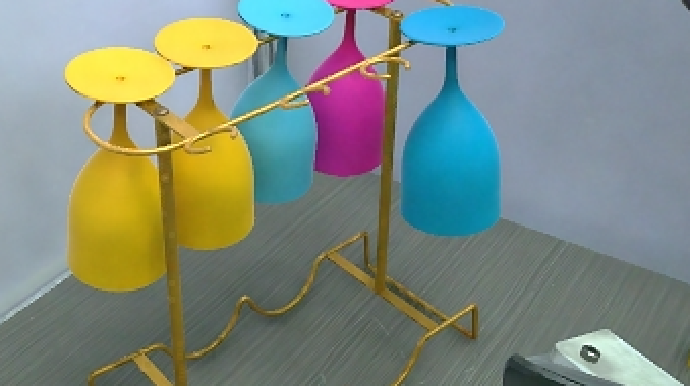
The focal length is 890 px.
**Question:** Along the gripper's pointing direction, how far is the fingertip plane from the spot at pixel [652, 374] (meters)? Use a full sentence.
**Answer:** Along the gripper's pointing direction, the spot at pixel [652, 374] lies ahead of the fingertips by 0.079 m.

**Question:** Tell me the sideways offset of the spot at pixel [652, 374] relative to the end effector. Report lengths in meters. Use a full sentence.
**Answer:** Compared with the fingertips, the spot at pixel [652, 374] sits off to the side by 0.125 m right.

